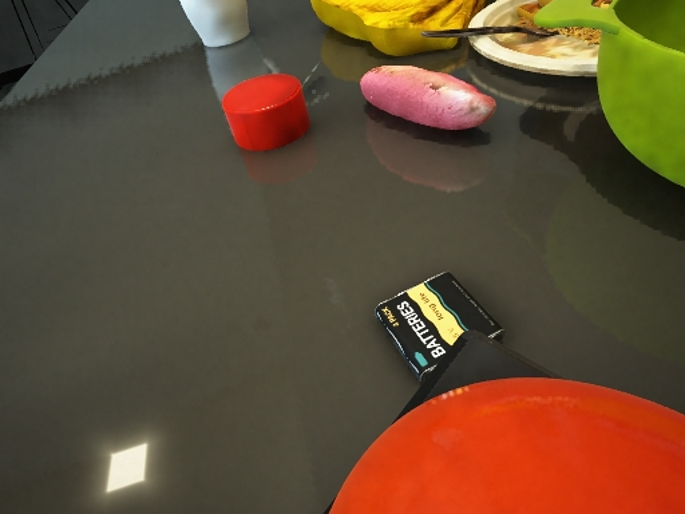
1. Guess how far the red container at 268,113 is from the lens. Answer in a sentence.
The scene depth at the red container at 268,113 is 32.0 centimetres.
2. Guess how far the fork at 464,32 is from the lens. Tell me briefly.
The scene depth at the fork at 464,32 is 37.8 centimetres.
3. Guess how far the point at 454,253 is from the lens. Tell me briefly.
The scene depth at the point at 454,253 is 23.0 centimetres.
